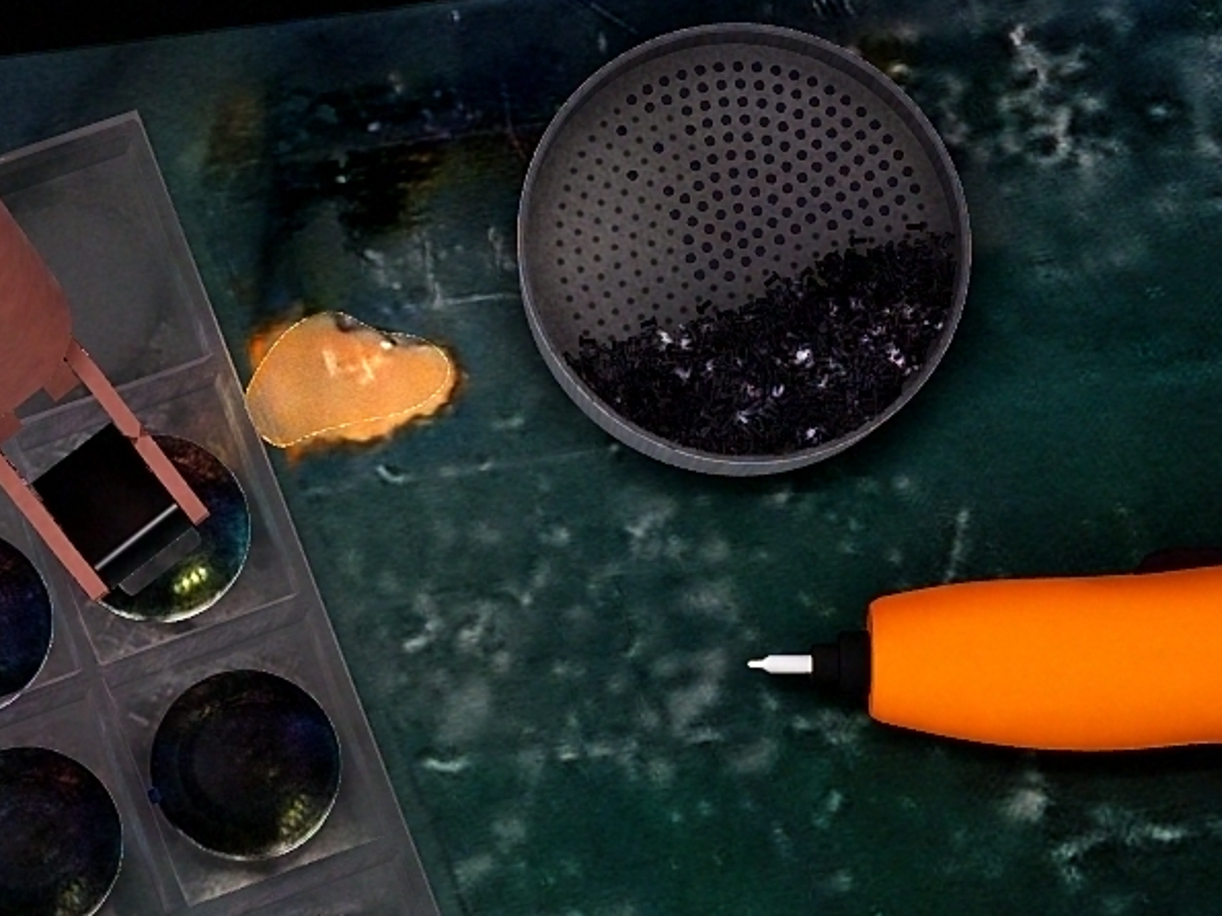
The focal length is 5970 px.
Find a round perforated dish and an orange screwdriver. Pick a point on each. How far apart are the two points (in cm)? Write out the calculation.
Round perforated dish: at (767, 150), depth ≈ 146.3 cm
Orange screwdriver: at (1017, 680), depth ≈ 141.9 cm
Gap in the image plane ≈ 14.0 cm
Depth gap = 146.3 − 141.9 = 4.4 cm
Straight-line distance = √(gap in the image plane² + depth gap²) = √(14.0² + 4.4²) = 14.7 cm
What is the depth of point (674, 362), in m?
1.443
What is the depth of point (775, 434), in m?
1.441
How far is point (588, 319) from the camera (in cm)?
144.8
